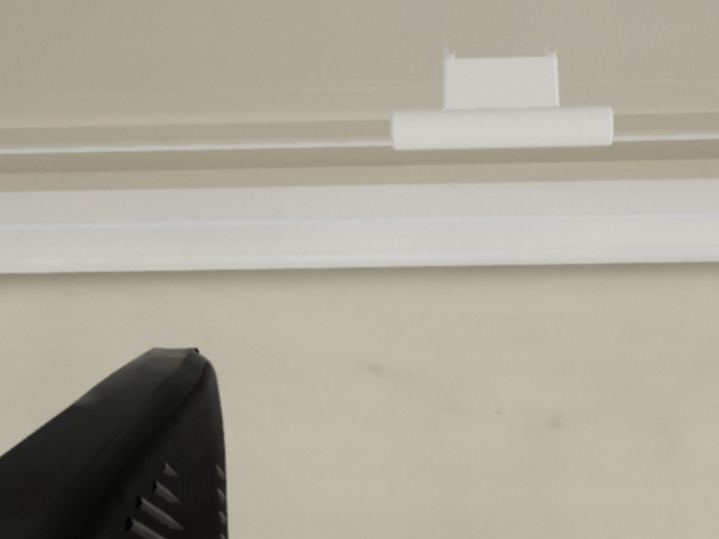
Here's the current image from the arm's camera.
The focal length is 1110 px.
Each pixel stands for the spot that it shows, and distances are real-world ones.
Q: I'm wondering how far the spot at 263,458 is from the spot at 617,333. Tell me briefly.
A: About 8.3 cm.
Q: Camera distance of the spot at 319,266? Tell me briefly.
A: About 25.7 cm.
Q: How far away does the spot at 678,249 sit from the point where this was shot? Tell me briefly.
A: Roughly 24.2 cm from the viewpoint.
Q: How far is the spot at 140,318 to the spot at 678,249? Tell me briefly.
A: Estimated: 12.3 cm.
